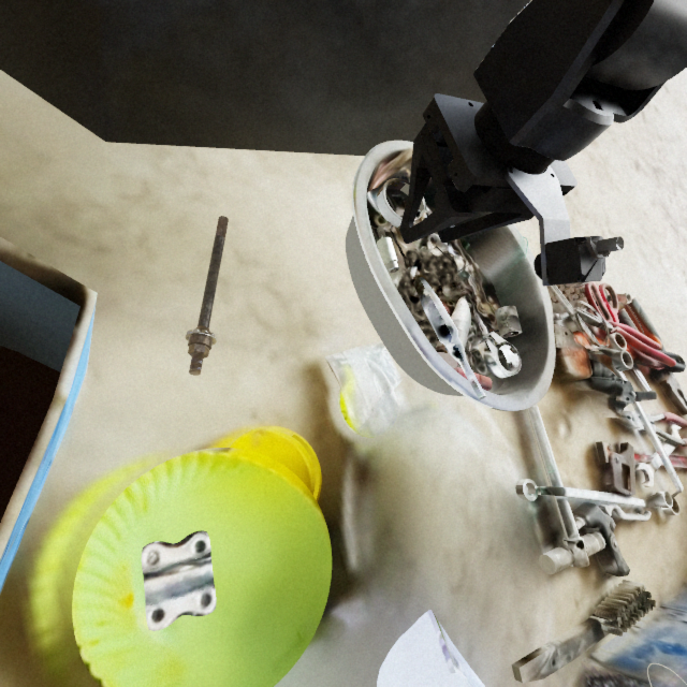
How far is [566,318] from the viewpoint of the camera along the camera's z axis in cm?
60.5

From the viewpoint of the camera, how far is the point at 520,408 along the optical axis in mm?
391

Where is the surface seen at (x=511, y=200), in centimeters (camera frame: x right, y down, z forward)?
(11.1, -9.5, 28.4)

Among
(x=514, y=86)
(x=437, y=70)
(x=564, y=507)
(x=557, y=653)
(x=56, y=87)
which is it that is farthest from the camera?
(x=564, y=507)

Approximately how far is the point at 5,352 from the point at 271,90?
0.281 meters

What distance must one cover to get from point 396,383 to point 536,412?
192 mm

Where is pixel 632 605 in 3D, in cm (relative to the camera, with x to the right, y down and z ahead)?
(31.1, 28.2, 46.1)

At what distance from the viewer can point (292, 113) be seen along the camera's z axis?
0.380 m

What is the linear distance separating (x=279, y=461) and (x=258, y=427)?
1.37 inches

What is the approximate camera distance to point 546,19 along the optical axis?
8.19 inches

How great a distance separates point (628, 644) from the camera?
45.5 centimetres

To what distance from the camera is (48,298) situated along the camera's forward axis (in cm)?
22.3

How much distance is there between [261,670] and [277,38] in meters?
0.446

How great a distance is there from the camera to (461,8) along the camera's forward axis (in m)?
0.329

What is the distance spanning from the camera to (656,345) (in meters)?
0.643

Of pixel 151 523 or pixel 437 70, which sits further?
pixel 437 70

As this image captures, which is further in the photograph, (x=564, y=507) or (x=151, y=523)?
(x=564, y=507)
